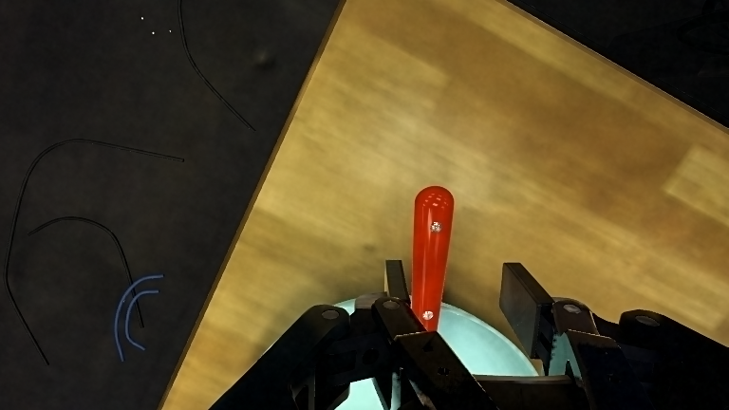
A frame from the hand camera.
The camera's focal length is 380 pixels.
| the spot at <642, 406> to the knife at <433, 272> dist | 0.108 meters |
| the spot at <632, 352> to the spot at <374, 400> dist | 0.166 meters |
| the spot at <571, 397> to the spot at <517, 401> dist | 0.013 meters |
| the spot at <719, 359> to the spot at <403, 338> dist | 0.077 meters |
| the spot at <632, 352> depth value | 0.109 meters |
| which nearer the spot at <571, 397> or the knife at <433, 272> | the spot at <571, 397> |
| the spot at <403, 338> range from camera | 0.094 meters |
